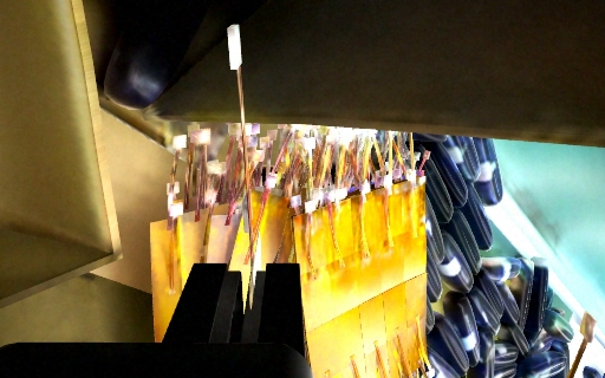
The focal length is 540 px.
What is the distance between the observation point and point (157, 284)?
0.285m

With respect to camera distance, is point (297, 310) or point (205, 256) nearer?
point (297, 310)

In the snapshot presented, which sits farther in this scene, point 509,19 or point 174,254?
point 174,254

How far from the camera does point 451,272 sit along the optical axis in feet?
1.815

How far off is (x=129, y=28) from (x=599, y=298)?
1.129 metres

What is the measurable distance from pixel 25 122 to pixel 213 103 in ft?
0.298

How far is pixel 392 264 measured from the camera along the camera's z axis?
0.368m

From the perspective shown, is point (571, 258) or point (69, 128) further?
point (571, 258)

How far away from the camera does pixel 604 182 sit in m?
1.023

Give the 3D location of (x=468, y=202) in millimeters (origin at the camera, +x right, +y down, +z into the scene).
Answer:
(173, 14, 564)

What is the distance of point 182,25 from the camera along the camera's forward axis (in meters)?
0.275

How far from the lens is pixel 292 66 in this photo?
9.84 inches

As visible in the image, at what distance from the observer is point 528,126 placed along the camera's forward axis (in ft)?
0.505

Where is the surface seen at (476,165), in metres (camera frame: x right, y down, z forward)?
(0.180, -0.024, 0.558)

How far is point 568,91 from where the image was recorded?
157 mm

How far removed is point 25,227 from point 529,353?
71.8 cm
